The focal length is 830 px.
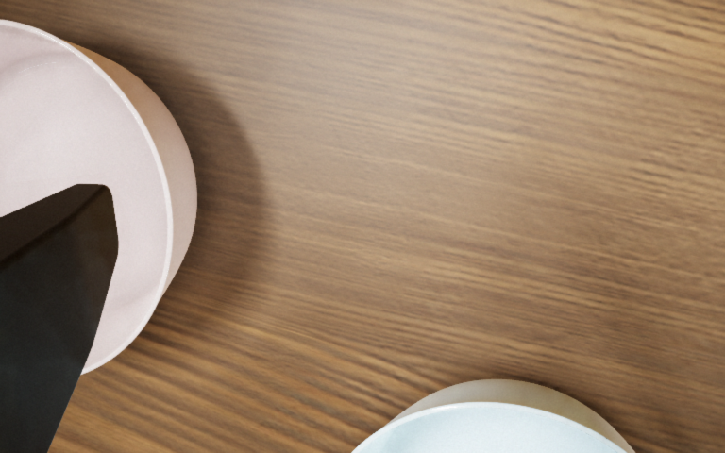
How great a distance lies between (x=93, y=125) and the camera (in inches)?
11.87

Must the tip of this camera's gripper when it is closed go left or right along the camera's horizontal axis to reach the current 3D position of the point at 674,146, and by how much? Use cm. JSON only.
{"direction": "right", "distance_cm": 8.7}

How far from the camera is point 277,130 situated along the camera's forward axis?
0.29m

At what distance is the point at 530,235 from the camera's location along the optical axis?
0.911 ft

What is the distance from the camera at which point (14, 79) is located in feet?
1.00

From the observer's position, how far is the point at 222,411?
1.055 feet

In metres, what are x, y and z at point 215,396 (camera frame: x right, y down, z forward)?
(-0.056, 0.066, 0.321)

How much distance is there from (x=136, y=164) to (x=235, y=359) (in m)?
0.08

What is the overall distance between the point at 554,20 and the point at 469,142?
4.7 centimetres

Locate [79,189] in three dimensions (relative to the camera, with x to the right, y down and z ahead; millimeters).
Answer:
(-35, -5, 104)

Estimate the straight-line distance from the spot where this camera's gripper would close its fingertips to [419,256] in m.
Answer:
0.18

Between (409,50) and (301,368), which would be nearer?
(409,50)

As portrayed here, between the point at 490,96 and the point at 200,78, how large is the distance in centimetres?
10.1

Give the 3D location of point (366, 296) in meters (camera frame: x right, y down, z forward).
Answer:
(0.002, 0.025, 0.296)

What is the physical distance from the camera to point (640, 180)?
265mm

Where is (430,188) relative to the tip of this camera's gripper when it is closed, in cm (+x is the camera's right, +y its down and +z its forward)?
(1.3, -1.4, 17.1)

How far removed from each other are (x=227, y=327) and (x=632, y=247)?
14.8 centimetres

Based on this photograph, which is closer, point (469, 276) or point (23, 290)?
point (23, 290)

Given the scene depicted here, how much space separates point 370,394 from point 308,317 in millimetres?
36

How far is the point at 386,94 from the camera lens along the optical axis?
0.28 m

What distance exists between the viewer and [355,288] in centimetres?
29.7

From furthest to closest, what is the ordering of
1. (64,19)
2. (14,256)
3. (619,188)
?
1. (64,19)
2. (619,188)
3. (14,256)

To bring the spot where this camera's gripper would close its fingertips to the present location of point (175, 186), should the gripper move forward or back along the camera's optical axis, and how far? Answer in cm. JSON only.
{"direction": "forward", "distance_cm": 14.9}

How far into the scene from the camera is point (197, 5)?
0.29 m

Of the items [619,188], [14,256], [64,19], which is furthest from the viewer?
[64,19]

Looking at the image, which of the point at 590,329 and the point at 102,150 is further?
the point at 102,150
